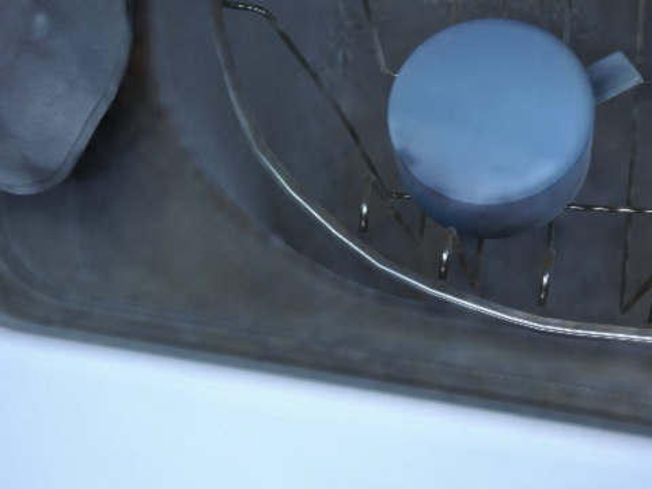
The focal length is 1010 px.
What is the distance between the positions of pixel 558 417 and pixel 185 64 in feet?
0.566

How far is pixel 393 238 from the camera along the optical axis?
1.471ft

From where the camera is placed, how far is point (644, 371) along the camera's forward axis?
24.1cm

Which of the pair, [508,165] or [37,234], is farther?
[508,165]

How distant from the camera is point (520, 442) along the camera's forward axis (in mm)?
225

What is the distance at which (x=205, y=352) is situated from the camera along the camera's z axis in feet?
0.813

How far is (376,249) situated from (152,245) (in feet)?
0.615

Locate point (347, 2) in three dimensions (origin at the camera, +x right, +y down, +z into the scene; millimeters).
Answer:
(10, -115, 480)

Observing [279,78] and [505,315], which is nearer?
[505,315]

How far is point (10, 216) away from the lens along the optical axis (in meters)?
0.278

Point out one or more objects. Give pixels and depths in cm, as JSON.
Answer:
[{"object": "light blue cup", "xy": [522, 162], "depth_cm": 34.8}]

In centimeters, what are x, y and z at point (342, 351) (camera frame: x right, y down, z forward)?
(0.4, 2.6, 24.7)

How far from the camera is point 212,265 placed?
269 mm

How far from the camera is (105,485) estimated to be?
0.237 meters

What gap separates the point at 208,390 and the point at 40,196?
0.080m

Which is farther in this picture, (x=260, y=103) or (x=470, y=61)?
(x=260, y=103)

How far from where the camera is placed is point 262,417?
0.236 metres

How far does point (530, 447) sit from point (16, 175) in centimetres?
14.4
